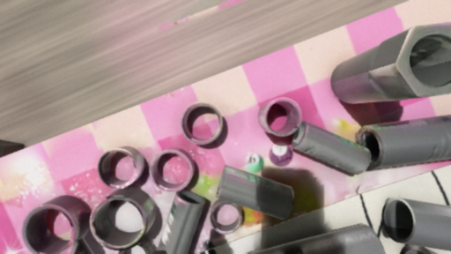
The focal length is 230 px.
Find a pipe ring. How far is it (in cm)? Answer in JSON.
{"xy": [203, 142], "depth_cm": 14.4}
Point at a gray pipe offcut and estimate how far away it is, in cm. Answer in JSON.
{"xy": [343, 150], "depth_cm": 13.9}
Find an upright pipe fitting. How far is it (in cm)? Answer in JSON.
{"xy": [370, 73], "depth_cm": 11.2}
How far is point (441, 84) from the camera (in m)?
0.10
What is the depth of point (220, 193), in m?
0.14
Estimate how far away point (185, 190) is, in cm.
15.5
